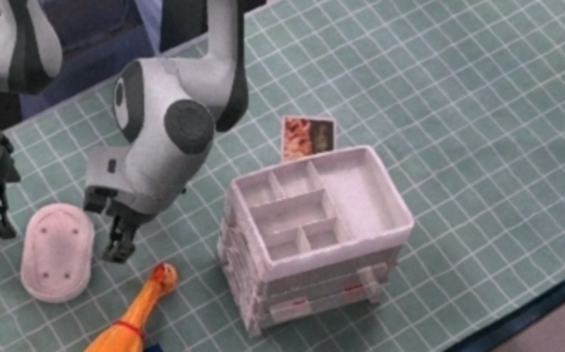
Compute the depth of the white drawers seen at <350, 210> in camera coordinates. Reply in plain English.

I'd say 171 centimetres.

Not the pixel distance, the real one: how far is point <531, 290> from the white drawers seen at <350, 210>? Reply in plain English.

Just about 36 centimetres.

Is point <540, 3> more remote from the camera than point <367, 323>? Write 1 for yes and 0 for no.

1

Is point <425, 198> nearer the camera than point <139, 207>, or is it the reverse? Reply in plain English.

Point <139, 207>, by the look of it.

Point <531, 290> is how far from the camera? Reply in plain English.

The depth is 189 centimetres.

